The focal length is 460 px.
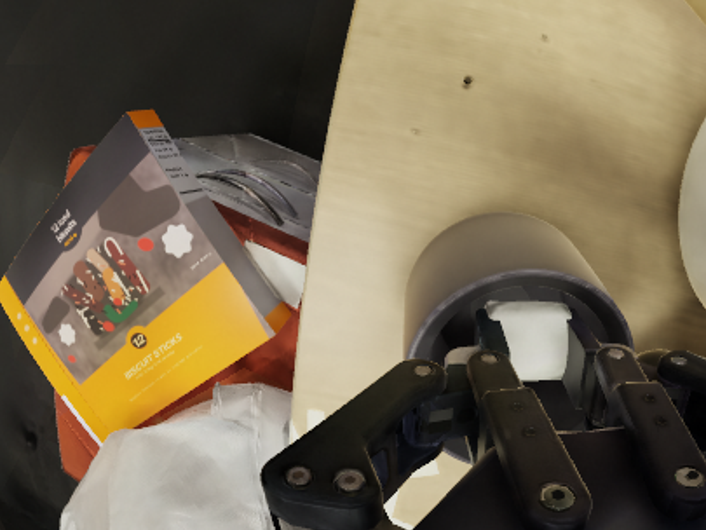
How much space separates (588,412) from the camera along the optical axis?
11.9cm

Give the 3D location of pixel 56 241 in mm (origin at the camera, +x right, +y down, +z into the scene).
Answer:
(-336, -21, 446)

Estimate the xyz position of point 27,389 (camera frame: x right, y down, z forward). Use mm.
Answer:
(-1268, 478, 1426)

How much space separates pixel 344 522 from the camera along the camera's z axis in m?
0.075

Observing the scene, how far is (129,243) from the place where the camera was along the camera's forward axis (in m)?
0.422

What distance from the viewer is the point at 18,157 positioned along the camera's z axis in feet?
3.744

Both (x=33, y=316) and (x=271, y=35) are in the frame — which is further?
(x=271, y=35)

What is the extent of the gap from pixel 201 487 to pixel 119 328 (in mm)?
186

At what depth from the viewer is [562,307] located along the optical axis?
0.147 metres

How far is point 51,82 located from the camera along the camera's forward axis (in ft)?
3.448

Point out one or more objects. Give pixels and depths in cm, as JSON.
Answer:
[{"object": "orange rectangular box", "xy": [95, 281], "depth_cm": 44.7}]

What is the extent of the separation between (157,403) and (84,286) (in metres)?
0.151

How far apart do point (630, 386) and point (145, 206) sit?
419mm

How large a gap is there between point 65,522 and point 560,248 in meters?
0.636

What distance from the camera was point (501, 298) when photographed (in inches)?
8.50

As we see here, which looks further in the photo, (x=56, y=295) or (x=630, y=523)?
(x=56, y=295)

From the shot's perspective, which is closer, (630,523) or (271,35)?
(630,523)

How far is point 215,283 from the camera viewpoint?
413mm
